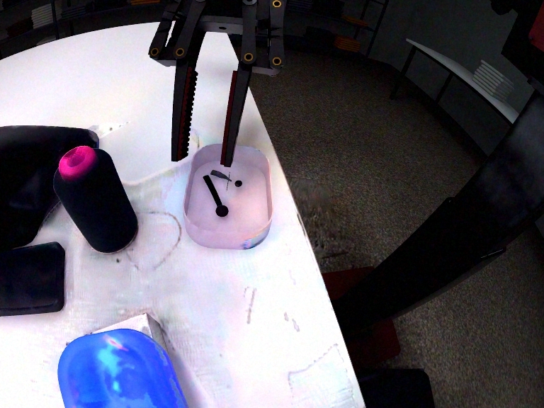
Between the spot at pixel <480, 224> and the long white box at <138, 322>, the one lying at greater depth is the spot at pixel <480, 224>.
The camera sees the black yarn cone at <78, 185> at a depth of 158 millimetres.
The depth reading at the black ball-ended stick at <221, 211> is 271 millimetres.
